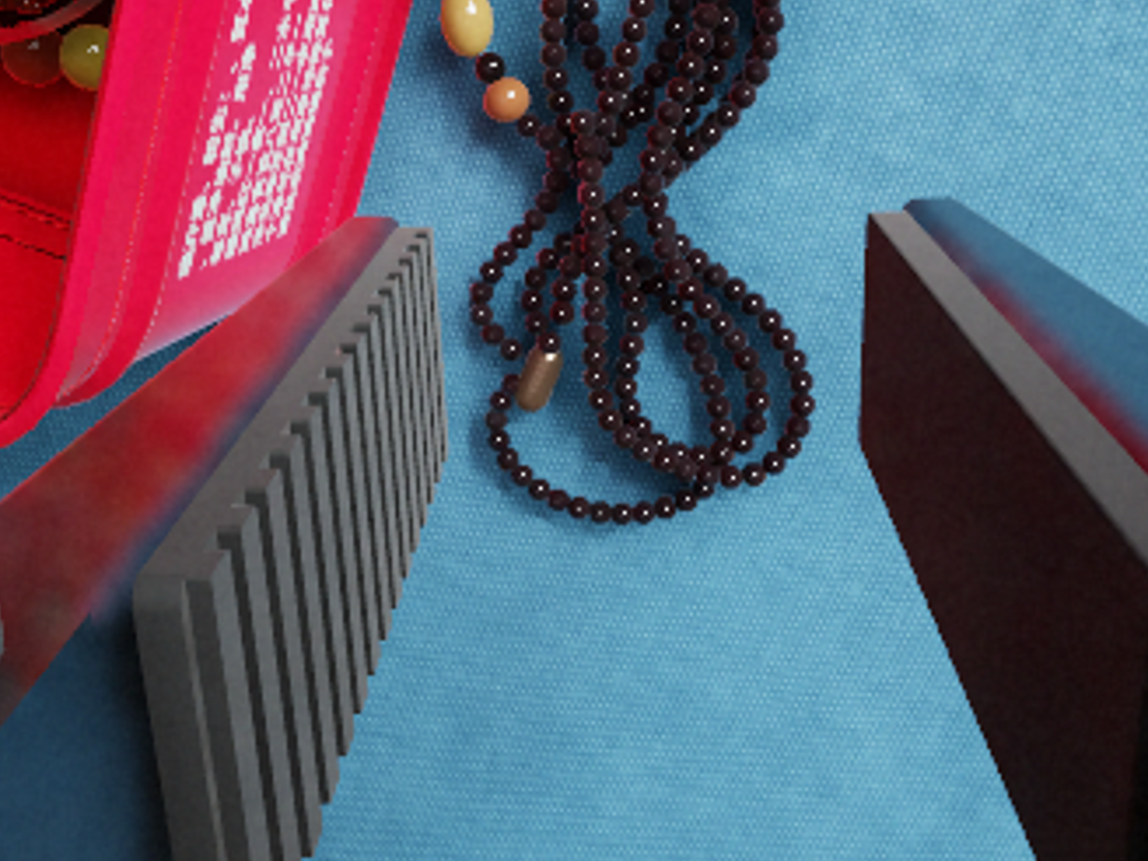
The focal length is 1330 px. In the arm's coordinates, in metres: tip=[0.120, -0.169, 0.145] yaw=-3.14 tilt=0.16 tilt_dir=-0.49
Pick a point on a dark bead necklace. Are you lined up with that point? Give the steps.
Dark bead necklace: at (715, 12)
Spot straight below the gripper: (711, 226)
Gap right in the image ≈ 0.001 m
Gap up in the image ≈ 0.026 m
Image right, in the arm's axes = (cos(yaw), sin(yaw)) = (cos(-3.14), sin(-3.14)) = (-1.000, -0.002)
Image up, in the arm's axes = (-sin(yaw), cos(yaw)) = (0.002, -1.000)
Move = gap right × image right + gap up × image up = 0.001 × (-1.000, -0.002) + 0.026 × (0.002, -1.000) = (-0.001, -0.026) m
Goal = tip + move = (0.120, -0.169) + (-0.001, -0.026) = (0.119, -0.195) m
Distance to move = √((-0.001)² + (-0.026)²) = 0.026 m
Lined up (within 0.02 m)? 0.026 ≥ 0.02, so no
